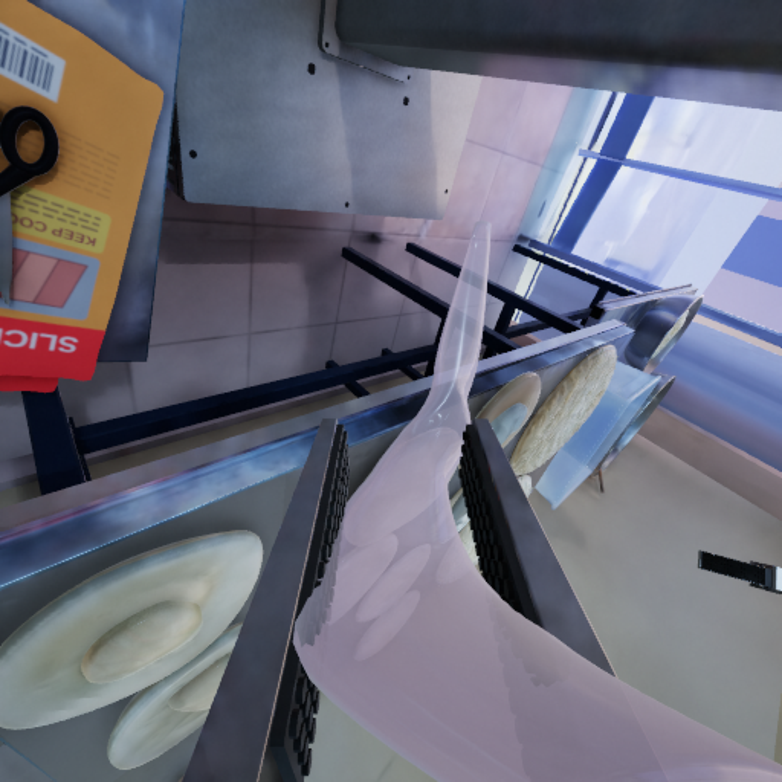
Q: Give the vertical distance between the gripper's pointing direction and the cream dough round at pixel <109, 631> in the hand-mounted camera view. Use centimeters. Answer in JSON. Use signs: + is down.
A: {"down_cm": 15.6}
Q: Along the gripper's forward direction, how far do the fingertips have left to the scissors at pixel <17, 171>, in centimeters? Answer in JSON.
A: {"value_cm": 18.5}
Q: To line the hand up with the scissors, how far left or right, and how far up or down, in centimeters? Answer in JSON. Use signs: + is right and down.
A: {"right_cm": -24.0, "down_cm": -7.5}
Q: Along the line the hand is pointing, how far ahead of the fingertips does the cream dough round at pixel <109, 631> lie, in centimeters? Answer in JSON.
A: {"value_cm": 2.9}
Q: Could you work out how far sideways the hand must move to line up with the cream dough round at pixel <109, 631>, in centimeters? Answer in JSON. Count right as positive.
A: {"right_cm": -16.7}
